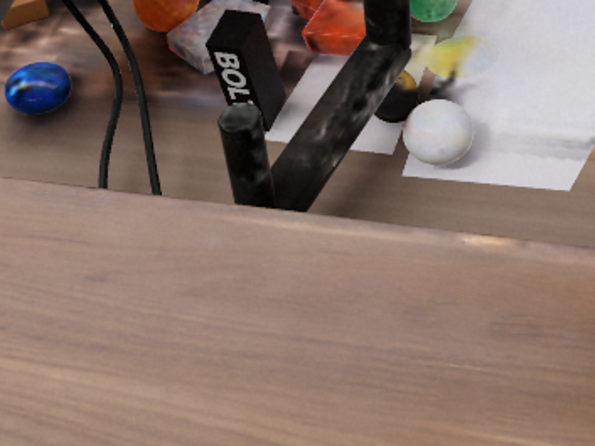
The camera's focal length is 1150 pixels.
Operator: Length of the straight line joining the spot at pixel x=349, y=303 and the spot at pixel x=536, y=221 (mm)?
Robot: 322
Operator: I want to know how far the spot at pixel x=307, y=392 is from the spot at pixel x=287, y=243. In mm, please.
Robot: 138
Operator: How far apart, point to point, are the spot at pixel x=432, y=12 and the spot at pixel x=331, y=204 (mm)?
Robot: 275
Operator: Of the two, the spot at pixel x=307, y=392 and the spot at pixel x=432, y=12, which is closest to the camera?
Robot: spot at pixel x=307, y=392
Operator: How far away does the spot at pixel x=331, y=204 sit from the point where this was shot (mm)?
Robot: 1141
